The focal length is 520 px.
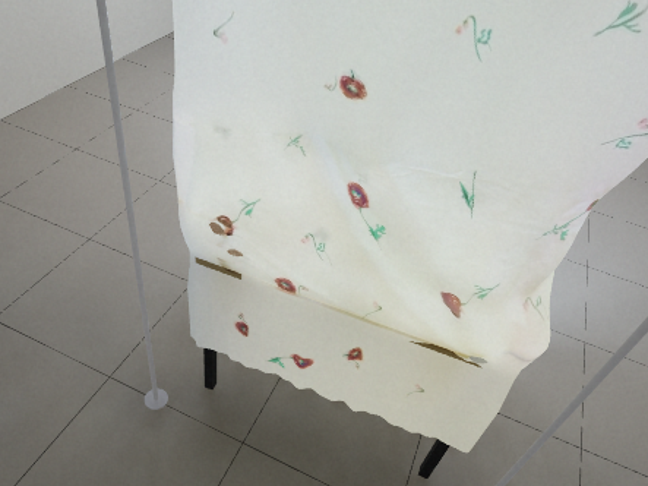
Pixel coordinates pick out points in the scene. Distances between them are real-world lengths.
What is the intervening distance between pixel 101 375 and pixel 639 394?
2308 millimetres

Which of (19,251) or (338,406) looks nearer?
(338,406)

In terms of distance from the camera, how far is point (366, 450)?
1934 millimetres

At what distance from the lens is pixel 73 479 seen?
167.8cm

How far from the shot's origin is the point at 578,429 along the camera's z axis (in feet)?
7.068

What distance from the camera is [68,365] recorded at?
1.996 m

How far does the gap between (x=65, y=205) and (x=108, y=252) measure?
457 mm

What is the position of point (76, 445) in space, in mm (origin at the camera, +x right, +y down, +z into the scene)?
(-883, 723, 1764)

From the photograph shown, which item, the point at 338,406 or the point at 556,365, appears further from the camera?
the point at 556,365

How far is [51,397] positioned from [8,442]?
208 millimetres

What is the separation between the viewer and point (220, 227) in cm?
135.1

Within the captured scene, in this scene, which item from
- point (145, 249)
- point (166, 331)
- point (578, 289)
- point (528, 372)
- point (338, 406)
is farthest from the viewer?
point (578, 289)

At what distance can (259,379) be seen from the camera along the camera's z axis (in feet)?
6.850

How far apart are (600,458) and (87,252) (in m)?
2.421

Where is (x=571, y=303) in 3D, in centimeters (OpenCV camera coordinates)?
(126.0, 31.7, 272.2)

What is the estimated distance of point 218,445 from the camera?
185.1 cm

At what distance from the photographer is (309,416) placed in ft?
6.562

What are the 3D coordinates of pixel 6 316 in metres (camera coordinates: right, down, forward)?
(-1.358, 0.317, 2.120)

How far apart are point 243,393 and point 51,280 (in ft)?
3.483

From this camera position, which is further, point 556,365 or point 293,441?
point 556,365

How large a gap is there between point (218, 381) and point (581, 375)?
1.613m

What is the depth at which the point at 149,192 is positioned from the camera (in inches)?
113.75

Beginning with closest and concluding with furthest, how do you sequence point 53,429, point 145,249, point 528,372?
point 53,429, point 528,372, point 145,249
